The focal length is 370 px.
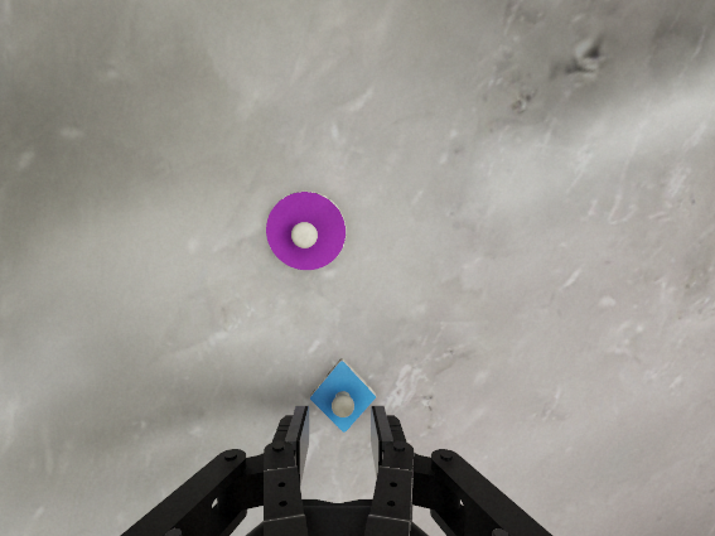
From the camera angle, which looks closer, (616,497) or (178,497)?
(178,497)

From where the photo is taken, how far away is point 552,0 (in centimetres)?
17.1

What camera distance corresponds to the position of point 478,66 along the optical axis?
178 mm

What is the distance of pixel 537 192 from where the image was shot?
19.7cm

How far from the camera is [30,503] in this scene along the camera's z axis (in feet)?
0.808

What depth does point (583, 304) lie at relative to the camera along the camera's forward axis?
0.216 meters

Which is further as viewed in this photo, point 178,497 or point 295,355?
point 295,355

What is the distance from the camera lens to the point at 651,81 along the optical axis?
18.3 centimetres

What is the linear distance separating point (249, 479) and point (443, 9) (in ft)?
0.721

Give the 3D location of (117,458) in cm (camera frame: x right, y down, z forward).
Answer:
(-15.5, 12.3, 23.8)

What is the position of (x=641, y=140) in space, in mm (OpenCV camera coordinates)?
(142, -64, 191)

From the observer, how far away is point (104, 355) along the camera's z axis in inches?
8.51

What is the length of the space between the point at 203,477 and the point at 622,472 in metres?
0.262

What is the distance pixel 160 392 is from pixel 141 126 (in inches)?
6.04

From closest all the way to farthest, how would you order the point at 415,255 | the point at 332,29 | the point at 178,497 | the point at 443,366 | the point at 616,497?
the point at 178,497, the point at 332,29, the point at 415,255, the point at 443,366, the point at 616,497

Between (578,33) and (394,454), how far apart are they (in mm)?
207

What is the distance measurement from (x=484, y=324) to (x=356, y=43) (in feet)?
0.535

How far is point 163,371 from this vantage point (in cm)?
22.0

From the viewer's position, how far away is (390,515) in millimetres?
115

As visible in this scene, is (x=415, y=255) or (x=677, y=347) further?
(x=677, y=347)

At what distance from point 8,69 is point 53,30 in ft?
0.099

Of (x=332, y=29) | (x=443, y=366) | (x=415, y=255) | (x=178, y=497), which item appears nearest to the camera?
(x=178, y=497)

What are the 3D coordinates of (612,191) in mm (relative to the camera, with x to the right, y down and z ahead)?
(132, -40, 198)
